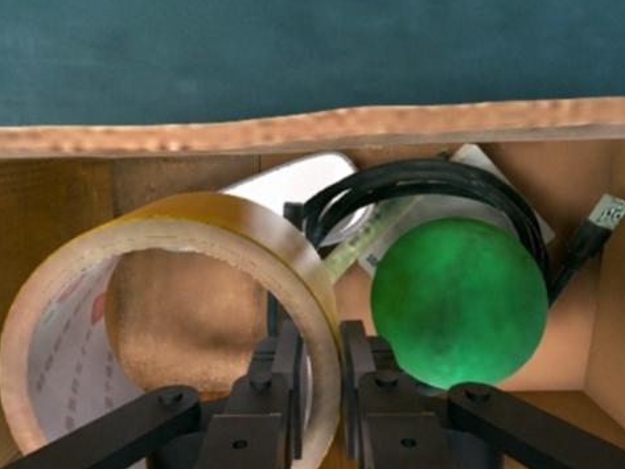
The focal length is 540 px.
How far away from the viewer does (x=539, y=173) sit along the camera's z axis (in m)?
0.24

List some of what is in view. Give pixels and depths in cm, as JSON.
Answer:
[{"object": "black usb cable", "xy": [515, 202], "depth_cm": 21.6}, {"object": "green ball", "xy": [459, 291], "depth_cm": 17.1}, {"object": "tape roll", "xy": [41, 369], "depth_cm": 14.9}]

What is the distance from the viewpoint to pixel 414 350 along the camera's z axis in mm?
180

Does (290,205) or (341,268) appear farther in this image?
(341,268)

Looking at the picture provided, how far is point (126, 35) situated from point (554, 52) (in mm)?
186

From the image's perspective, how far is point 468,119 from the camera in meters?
0.09

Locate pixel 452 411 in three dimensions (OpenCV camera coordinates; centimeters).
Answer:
(2.8, 3.5, 10.8)

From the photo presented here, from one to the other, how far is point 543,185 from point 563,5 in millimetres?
77

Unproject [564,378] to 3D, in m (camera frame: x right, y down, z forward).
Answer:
(0.120, 0.069, 0.256)

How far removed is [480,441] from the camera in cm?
10.5

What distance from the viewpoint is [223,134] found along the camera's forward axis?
8.2cm

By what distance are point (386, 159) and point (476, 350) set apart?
3.79 inches

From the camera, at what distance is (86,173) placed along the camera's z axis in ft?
0.69

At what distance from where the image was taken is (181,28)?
23.1 cm

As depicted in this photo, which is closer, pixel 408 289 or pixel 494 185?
pixel 408 289

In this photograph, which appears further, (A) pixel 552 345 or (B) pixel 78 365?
(A) pixel 552 345

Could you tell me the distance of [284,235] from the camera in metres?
0.16

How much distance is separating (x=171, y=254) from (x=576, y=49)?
0.20 m
